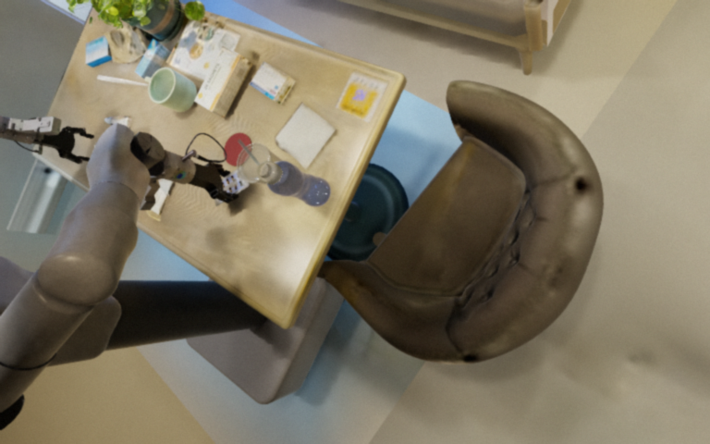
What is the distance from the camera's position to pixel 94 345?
0.94 m

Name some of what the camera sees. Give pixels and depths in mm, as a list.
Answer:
- white napkin [315,131]: 1019 mm
- light blue box [156,51]: 1234 mm
- translucent blue water bottle [312,195]: 930 mm
- light green mug [165,86]: 1210 mm

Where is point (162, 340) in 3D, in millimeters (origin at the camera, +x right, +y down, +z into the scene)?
(-517, 319, 1149)

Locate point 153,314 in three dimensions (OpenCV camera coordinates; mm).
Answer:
(-505, 232, 1071)

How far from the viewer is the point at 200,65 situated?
1212 millimetres

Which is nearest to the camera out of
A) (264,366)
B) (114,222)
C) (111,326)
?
(114,222)

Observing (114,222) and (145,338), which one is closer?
(114,222)

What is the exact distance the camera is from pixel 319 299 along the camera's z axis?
146.8cm

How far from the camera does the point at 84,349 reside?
0.93 m

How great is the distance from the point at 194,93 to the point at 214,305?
61.1cm

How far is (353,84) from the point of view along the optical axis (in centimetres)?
100.4

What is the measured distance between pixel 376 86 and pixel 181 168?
0.46m

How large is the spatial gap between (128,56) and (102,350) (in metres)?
0.89

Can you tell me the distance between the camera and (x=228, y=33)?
1.18 meters

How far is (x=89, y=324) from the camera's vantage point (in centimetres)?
90.6

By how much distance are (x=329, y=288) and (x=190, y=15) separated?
925 millimetres

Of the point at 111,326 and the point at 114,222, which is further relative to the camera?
the point at 111,326

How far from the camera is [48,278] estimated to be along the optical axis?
51.4 centimetres
